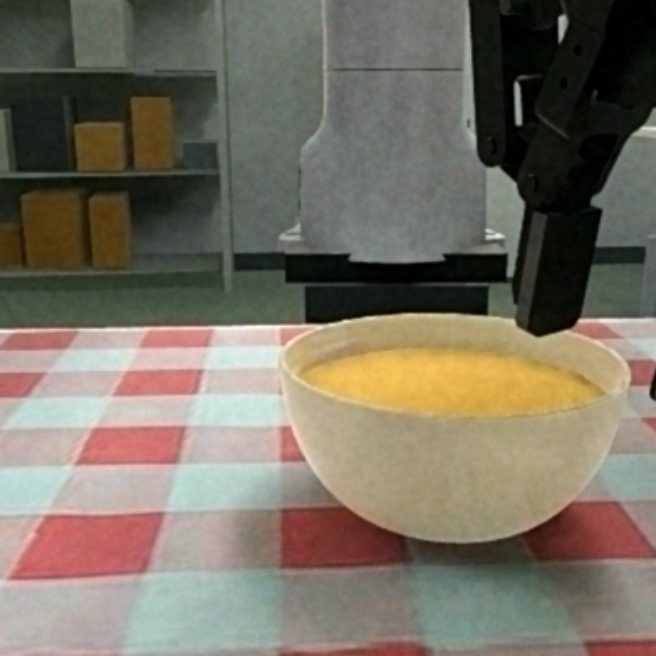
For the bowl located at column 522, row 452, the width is 9.8 cm.
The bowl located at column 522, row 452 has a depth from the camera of 24.3 cm.
